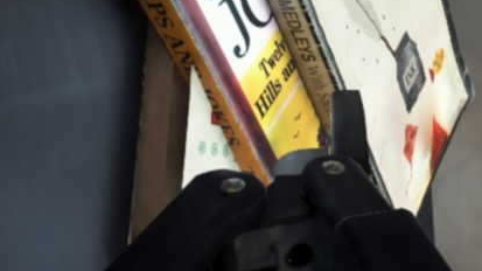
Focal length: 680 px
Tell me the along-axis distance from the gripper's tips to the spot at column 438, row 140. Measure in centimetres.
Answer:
13.9 cm.
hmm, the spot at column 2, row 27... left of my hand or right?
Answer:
Left.
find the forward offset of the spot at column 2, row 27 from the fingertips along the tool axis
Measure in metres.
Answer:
0.010 m.
